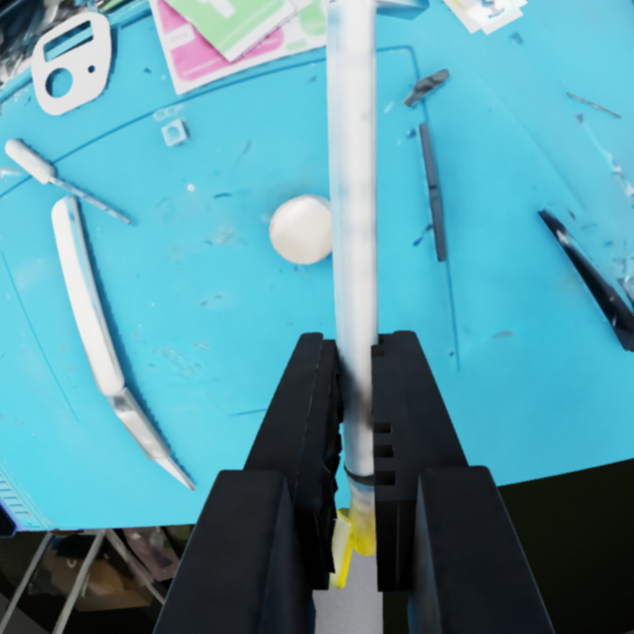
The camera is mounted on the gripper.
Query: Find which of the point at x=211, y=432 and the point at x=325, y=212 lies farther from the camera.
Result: The point at x=211, y=432
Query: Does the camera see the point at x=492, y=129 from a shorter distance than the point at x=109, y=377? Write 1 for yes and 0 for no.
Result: 1
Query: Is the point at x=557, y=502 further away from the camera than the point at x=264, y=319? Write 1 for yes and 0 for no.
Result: 1
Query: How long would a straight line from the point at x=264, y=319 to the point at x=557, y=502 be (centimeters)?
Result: About 133.4 cm
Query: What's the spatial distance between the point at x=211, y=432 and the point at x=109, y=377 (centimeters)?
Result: About 4.6 cm
